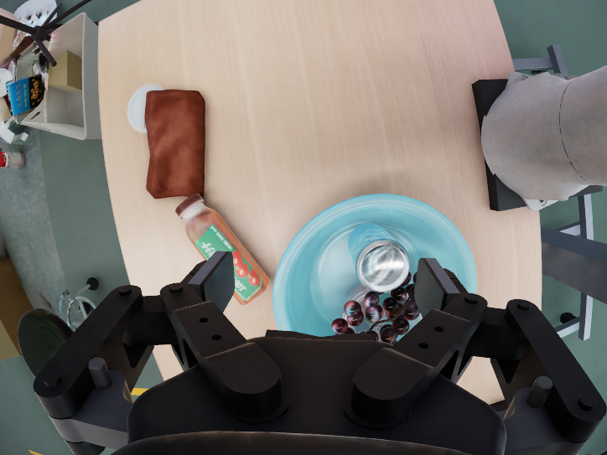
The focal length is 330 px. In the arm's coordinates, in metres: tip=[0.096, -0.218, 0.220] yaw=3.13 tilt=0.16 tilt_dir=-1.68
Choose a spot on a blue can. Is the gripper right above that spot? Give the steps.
Blue can: at (387, 261)
Where the gripper would land: (325, 221)
Gap right in the picture ≈ 0.059 m
Gap up in the picture ≈ -0.032 m
Picture right, in the arm's axes = (cos(yaw), sin(yaw)) = (cos(3.13), sin(3.13)) = (-1.000, 0.012)
Picture up, in the arm's axes = (-sin(yaw), cos(yaw)) = (-0.012, -1.000)
Move = gap right × picture right + gap up × picture up = 0.059 × (-1.000, 0.012) + (-0.032) × (-0.012, -1.000) = (-0.059, 0.033) m
Target = tip + move = (0.096, -0.218) + (-0.059, 0.033) = (0.037, -0.185) m
Length of the move = √((-0.059)² + 0.033²) = 0.068 m
Lined up (within 0.02 m)? 0.068 ≥ 0.02, so no
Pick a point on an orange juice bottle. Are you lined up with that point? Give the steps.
Orange juice bottle: at (203, 235)
Where the gripper would land: (325, 221)
Gap right in the picture ≈ -0.143 m
Gap up in the picture ≈ -0.026 m
Picture right, in the arm's axes = (cos(yaw), sin(yaw)) = (cos(3.13), sin(3.13)) = (-1.000, 0.012)
Picture up, in the arm's axes = (-sin(yaw), cos(yaw)) = (-0.012, -1.000)
Move = gap right × picture right + gap up × picture up = -0.143 × (-1.000, 0.012) + (-0.026) × (-0.012, -1.000) = (0.143, 0.024) m
Target = tip + move = (0.096, -0.218) + (0.143, 0.024) = (0.239, -0.194) m
Length of the move = √(0.143² + 0.024²) = 0.145 m
Lined up (within 0.02 m)? 0.145 ≥ 0.02, so no
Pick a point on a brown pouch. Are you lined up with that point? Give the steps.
Brown pouch: at (167, 142)
Where the gripper would land: (325, 221)
Gap right in the picture ≈ -0.208 m
Gap up in the picture ≈ 0.088 m
Picture right, in the arm's axes = (cos(yaw), sin(yaw)) = (cos(3.13), sin(3.13)) = (-1.000, 0.012)
Picture up, in the arm's axes = (-sin(yaw), cos(yaw)) = (-0.012, -1.000)
Move = gap right × picture right + gap up × picture up = -0.208 × (-1.000, 0.012) + 0.088 × (-0.012, -1.000) = (0.207, -0.090) m
Target = tip + move = (0.096, -0.218) + (0.207, -0.090) = (0.303, -0.308) m
Length of the move = √(0.207² + (-0.090)²) = 0.226 m
Lined up (within 0.02 m)? 0.226 ≥ 0.02, so no
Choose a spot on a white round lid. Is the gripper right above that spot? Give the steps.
White round lid: at (136, 111)
Where the gripper would land: (325, 221)
Gap right in the picture ≈ -0.269 m
Gap up in the picture ≈ 0.134 m
Picture right, in the arm's axes = (cos(yaw), sin(yaw)) = (cos(3.13), sin(3.13)) = (-1.000, 0.012)
Picture up, in the arm's axes = (-sin(yaw), cos(yaw)) = (-0.012, -1.000)
Move = gap right × picture right + gap up × picture up = -0.269 × (-1.000, 0.012) + 0.134 × (-0.012, -1.000) = (0.267, -0.137) m
Target = tip + move = (0.096, -0.218) + (0.267, -0.137) = (0.363, -0.355) m
Length of the move = √(0.267² + (-0.137)²) = 0.300 m
Lined up (within 0.02 m)? 0.300 ≥ 0.02, so no
